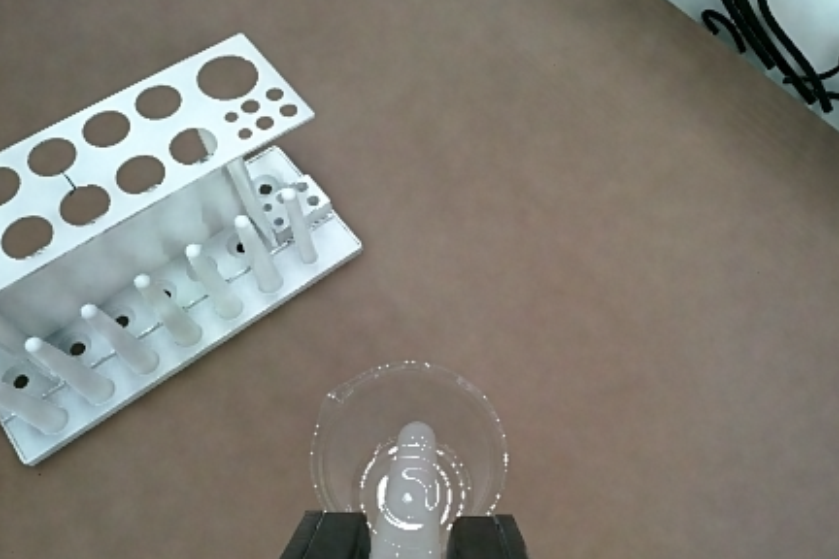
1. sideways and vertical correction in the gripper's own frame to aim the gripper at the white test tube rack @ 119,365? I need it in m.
0.172 m to the left and 0.031 m up
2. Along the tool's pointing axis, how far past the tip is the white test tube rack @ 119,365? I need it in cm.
approx. 20.1 cm
